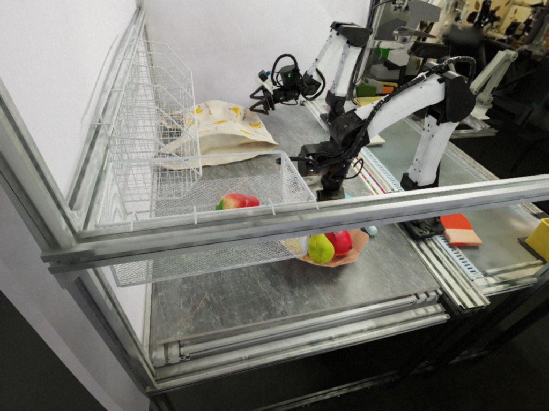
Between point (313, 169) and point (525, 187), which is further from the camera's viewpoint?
point (313, 169)

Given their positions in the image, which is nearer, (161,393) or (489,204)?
(489,204)

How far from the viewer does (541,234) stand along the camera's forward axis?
0.848m

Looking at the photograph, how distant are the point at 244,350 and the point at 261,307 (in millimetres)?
97

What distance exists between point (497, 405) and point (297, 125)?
1.500m

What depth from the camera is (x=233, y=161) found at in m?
1.101

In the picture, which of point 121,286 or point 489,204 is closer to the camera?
point 121,286

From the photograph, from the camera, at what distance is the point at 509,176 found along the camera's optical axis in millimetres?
1720

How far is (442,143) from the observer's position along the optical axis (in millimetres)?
728

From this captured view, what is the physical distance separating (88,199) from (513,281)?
1010 millimetres

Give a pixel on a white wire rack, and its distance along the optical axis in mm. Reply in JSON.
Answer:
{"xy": [132, 91], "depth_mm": 719}

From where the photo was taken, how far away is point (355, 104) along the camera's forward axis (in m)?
1.590

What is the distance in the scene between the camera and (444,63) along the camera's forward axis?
0.608 meters

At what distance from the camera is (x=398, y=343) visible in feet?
4.642

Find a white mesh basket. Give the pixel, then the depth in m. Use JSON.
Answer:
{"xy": [116, 208], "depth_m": 0.420}

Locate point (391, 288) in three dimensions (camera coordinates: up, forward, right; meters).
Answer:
(-0.213, 0.746, 0.298)

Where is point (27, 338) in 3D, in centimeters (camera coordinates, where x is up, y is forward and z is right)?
(-58.8, 128.9, -109.2)

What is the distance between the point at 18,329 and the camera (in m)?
1.312

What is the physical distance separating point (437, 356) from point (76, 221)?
63.58 inches
